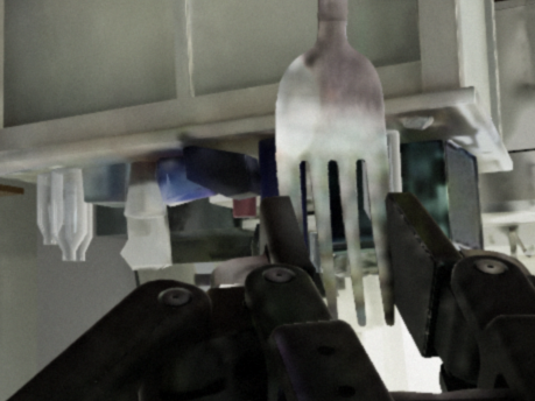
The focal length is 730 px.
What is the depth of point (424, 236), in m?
0.15
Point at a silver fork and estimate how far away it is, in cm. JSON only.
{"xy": [309, 96], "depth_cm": 17.4}
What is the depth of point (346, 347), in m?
0.10
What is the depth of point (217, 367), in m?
0.12
